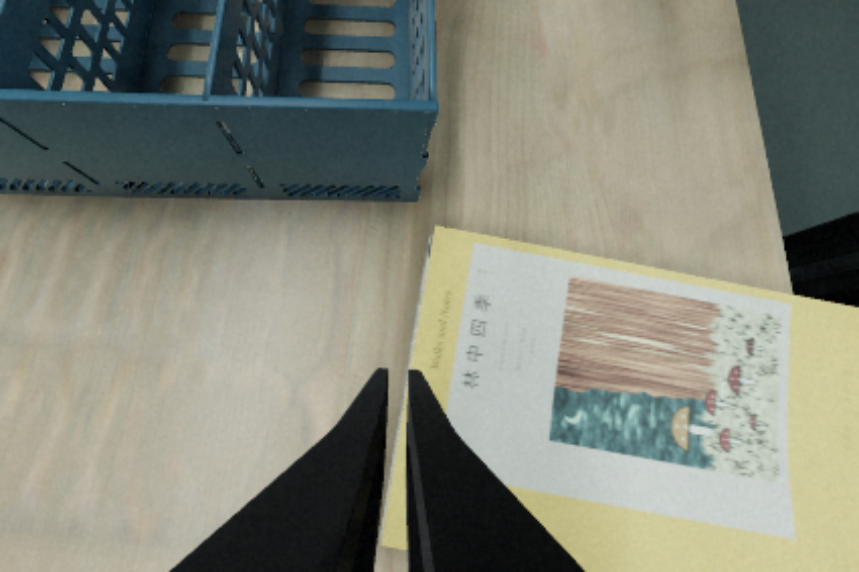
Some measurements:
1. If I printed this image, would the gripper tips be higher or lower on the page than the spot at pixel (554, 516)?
Higher
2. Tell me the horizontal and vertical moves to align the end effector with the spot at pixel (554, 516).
Right: 0.068 m and down: 0.105 m
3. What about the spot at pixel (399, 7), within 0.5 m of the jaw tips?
Yes
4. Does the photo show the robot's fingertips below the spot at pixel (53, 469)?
No
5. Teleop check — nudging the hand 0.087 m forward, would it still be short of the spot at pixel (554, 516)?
No
